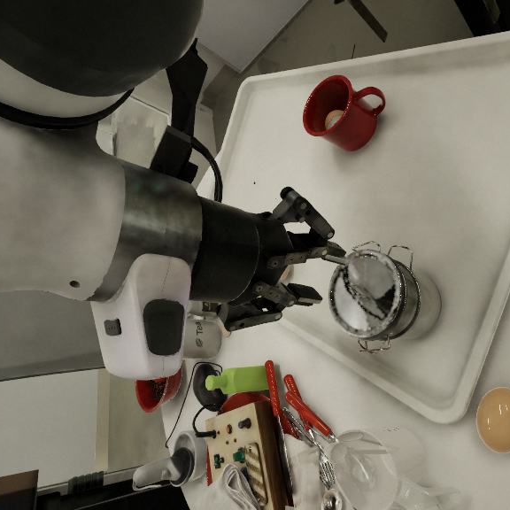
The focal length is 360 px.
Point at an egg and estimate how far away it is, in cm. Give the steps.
Pixel: (498, 435)
Edges: (502, 387), (502, 453)
Apparent size = 453 - 387 = 66 px
Real size ≈ 6.1 cm
Distance = focal length × real size / apparent size = 360 × 6.1 / 66 = 33.3 cm
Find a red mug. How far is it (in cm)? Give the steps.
Pixel: (356, 137)
Edges: (308, 98), (377, 125)
Apparent size = √((377 - 308)² + (125 - 98)²) = 74 px
Real size ≈ 11.4 cm
Distance = focal length × real size / apparent size = 360 × 11.4 / 74 = 55.5 cm
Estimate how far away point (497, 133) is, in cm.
42.8
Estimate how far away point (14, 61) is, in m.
0.127
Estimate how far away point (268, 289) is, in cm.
30.4
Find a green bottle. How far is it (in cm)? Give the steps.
Pixel: (255, 376)
Edges: (205, 383), (266, 376)
Apparent size = √((266 - 205)² + (383 - 376)²) = 61 px
Real size ≈ 10.4 cm
Distance = focal length × real size / apparent size = 360 × 10.4 / 61 = 61.4 cm
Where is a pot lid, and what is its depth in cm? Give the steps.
Pixel: (361, 306)
Edges: (365, 249), (365, 337)
Apparent size = 337 - 249 = 88 px
Real size ≈ 10.0 cm
Distance = focal length × real size / apparent size = 360 × 10.0 / 88 = 40.9 cm
